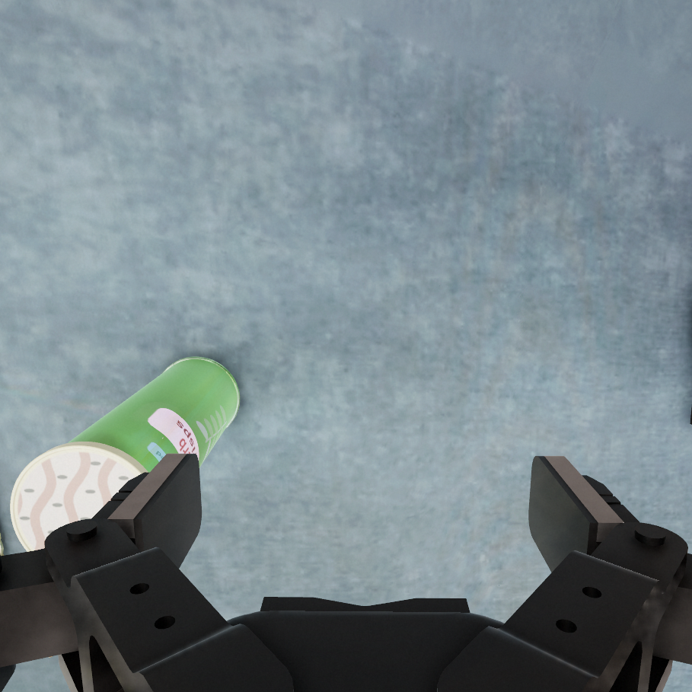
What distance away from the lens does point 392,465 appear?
18.35 inches

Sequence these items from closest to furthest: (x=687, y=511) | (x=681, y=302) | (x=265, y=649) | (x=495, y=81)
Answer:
(x=265, y=649) < (x=495, y=81) < (x=681, y=302) < (x=687, y=511)

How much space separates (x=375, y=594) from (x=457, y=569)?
0.074 m

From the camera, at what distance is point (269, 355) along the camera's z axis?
0.450 meters

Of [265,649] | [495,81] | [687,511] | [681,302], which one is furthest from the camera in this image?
[687,511]

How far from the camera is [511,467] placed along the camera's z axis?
465 millimetres

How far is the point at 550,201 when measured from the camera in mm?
423

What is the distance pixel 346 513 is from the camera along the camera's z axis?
475 mm

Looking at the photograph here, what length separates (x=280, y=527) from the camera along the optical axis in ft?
1.570

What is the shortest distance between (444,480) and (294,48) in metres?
0.349

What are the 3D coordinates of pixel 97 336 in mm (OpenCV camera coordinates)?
(-194, -8, 449)

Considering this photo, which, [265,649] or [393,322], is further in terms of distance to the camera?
[393,322]

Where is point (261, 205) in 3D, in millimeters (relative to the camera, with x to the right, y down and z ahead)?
(-63, -104, 427)

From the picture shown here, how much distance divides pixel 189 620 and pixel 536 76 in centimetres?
43.4

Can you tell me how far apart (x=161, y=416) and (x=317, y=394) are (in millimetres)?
156

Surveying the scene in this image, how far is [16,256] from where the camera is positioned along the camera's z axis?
43.8 cm

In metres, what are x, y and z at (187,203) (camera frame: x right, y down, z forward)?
(-0.118, -0.106, 0.428)

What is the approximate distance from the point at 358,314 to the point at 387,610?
36.4 cm

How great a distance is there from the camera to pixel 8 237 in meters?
0.435

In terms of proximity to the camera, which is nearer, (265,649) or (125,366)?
(265,649)

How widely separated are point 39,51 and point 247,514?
1.244ft

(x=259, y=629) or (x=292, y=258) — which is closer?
(x=259, y=629)

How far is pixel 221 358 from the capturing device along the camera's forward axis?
45.1cm
